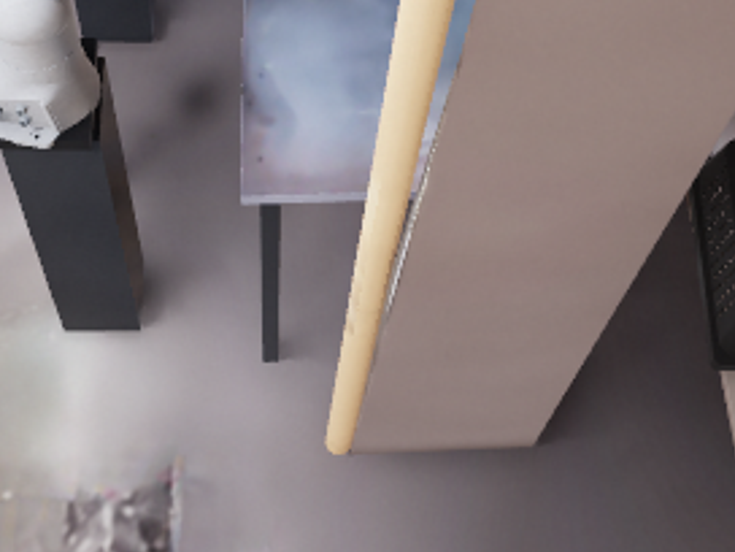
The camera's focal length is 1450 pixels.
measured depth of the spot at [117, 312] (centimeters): 266
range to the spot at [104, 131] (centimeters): 213
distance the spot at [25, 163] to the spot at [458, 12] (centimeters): 67
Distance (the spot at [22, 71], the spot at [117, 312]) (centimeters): 80
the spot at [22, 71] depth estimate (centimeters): 193
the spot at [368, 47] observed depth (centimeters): 214
